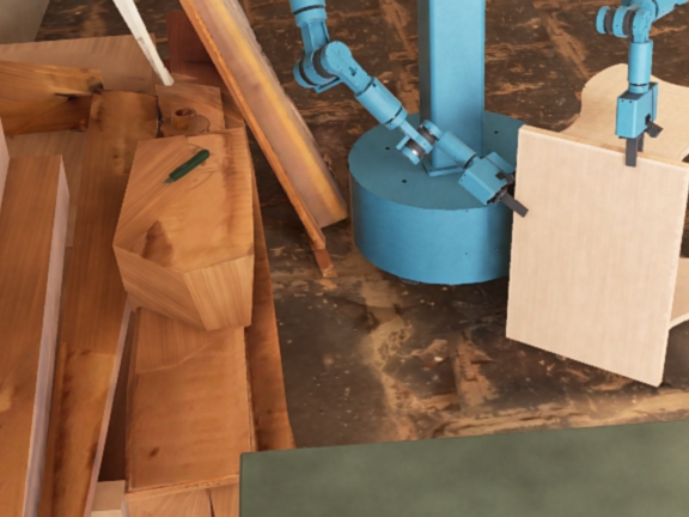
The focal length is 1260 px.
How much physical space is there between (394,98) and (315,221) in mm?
627

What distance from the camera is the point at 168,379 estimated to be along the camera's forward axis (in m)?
2.34

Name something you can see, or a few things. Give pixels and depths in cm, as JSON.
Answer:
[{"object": "cream curved wooden stool", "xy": [615, 217], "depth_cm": 282.8}, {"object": "plank", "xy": [37, 225], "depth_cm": 263.0}, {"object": "thick wooden block", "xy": [176, 256], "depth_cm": 242.3}]

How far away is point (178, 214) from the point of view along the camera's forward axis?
8.309 ft

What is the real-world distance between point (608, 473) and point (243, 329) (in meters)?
1.08

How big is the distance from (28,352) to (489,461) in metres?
1.02

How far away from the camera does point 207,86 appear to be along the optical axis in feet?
11.16

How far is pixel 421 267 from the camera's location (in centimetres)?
326.2

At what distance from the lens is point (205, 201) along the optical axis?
2.57 meters

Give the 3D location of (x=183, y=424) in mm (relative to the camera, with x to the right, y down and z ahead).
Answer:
(-288, 296, 2244)

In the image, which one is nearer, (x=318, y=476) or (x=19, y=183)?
(x=318, y=476)

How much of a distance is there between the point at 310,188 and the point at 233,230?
43.21 inches

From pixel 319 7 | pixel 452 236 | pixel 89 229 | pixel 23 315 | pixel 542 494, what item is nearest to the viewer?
pixel 542 494

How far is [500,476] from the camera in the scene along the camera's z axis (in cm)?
154.9

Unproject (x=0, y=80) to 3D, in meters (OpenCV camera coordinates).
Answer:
(-0.942, -0.487, 3.429)

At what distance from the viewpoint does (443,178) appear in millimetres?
3280

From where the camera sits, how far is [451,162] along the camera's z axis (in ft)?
10.84

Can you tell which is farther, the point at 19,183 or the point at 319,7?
the point at 319,7
